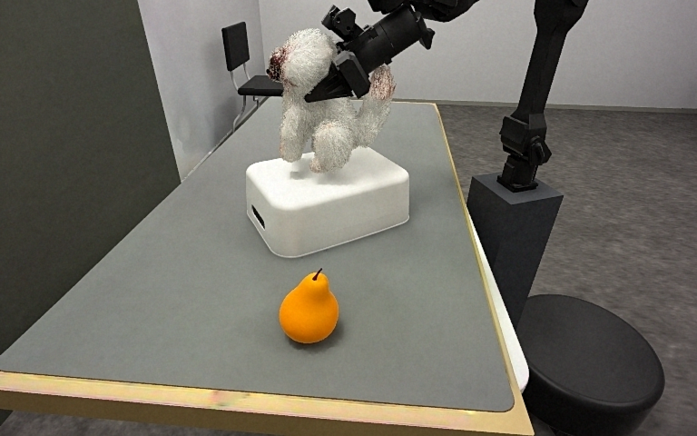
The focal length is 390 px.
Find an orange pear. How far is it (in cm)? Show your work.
Position in the image: (319, 309)
Edges: (280, 324), (334, 297)
Span in pixels = √((334 − 280)² + (324 − 297)²) = 60 px
Actual span ≈ 7.3 cm
Distance = focal length × actual span / span in pixels = 390 × 7.3 / 60 = 47.5 cm
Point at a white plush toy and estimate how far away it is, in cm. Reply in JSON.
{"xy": [342, 127], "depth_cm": 62.0}
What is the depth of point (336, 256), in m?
0.643
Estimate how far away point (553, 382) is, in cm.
107.9
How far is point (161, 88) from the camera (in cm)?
214.2
